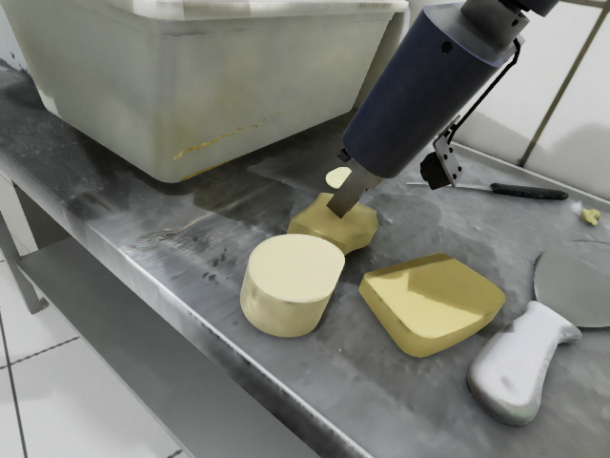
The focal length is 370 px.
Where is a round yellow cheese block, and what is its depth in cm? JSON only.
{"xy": [294, 299], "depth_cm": 22.9}
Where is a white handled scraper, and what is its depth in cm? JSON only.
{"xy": [557, 301], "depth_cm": 31.0}
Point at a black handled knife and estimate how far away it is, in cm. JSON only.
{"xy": [534, 193], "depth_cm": 46.4}
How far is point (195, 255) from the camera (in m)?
0.31
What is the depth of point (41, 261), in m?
1.08
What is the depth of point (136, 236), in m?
0.32
